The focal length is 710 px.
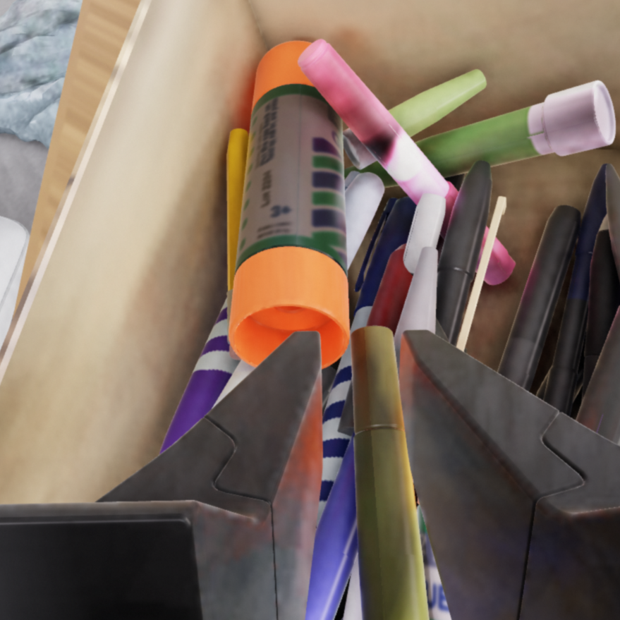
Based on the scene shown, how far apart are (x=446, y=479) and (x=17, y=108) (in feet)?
3.481

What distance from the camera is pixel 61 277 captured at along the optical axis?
0.136 meters

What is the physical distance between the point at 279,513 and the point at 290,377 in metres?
0.026

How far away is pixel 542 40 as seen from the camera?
0.197 metres

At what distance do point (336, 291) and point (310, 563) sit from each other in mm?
70

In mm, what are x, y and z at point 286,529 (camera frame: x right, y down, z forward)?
(-2, 21, 68)

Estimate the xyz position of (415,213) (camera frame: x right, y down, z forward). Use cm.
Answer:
(2.9, -2.6, 19.1)

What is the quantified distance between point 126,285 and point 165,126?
0.040m

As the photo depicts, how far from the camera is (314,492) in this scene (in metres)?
0.092

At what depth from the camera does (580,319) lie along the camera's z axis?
0.192m

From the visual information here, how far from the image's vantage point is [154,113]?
0.162m

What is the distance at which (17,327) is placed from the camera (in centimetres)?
12.6

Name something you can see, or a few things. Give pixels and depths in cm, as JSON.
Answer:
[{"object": "pens", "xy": [575, 123], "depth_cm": 18.0}, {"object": "pink highlighter", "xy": [336, 89], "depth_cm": 17.7}]

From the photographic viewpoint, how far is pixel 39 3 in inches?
41.81

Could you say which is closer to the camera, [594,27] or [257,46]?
[594,27]

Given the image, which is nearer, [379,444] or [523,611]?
[523,611]

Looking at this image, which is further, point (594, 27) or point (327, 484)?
point (594, 27)

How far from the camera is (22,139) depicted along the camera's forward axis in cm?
99.5
